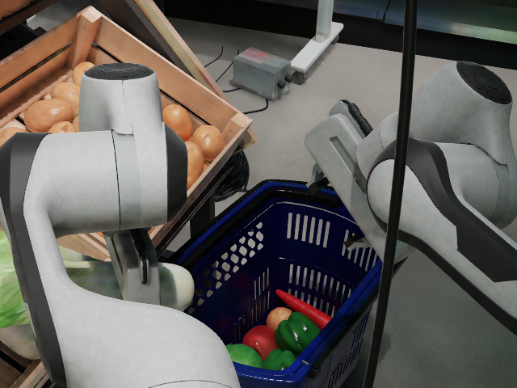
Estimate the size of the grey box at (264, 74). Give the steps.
Physical size ≈ 19.8 cm
Edge pixels: (233, 63), (289, 84)
Apparent size = √((289 − 233)² + (84 − 63)²) = 60 px
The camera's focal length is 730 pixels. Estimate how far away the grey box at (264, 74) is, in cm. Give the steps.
Distance = focal length × physical size ÷ apparent size = 730 × 19.8 ÷ 60 = 240.9 cm
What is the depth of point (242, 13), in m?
2.800
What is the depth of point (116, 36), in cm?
137.6
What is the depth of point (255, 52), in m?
2.446
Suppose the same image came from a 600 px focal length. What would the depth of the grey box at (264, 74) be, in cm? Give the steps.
Distance = focal length × physical size ÷ apparent size = 600 × 19.8 ÷ 60 = 198.0 cm
